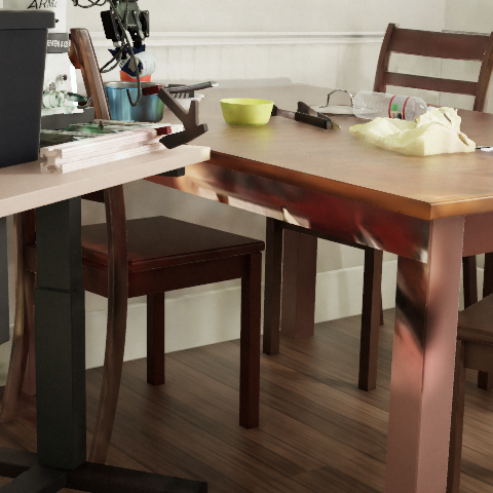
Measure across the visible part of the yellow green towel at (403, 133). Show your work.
Physical size ≈ 22.7 cm
Opposite edges: (356, 137), (459, 129)
Size in the image = √((459 − 356)² + (137 − 129)²) = 103 px
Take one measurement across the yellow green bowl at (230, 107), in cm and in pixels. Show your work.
Physical size ≈ 10.8 cm
Opposite edges: (221, 112), (270, 112)
Size in the image = 270 − 221 = 49 px
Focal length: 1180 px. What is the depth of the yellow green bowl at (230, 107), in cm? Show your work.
Distance from the camera = focal length × physical size / size in the image = 1180 × 10.8 / 49 = 260.1 cm
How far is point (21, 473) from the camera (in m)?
2.36
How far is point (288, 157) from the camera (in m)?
2.19
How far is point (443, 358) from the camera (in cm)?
194.4
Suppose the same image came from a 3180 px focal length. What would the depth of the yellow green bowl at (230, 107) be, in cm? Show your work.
Distance from the camera = focal length × physical size / size in the image = 3180 × 10.8 / 49 = 700.9 cm
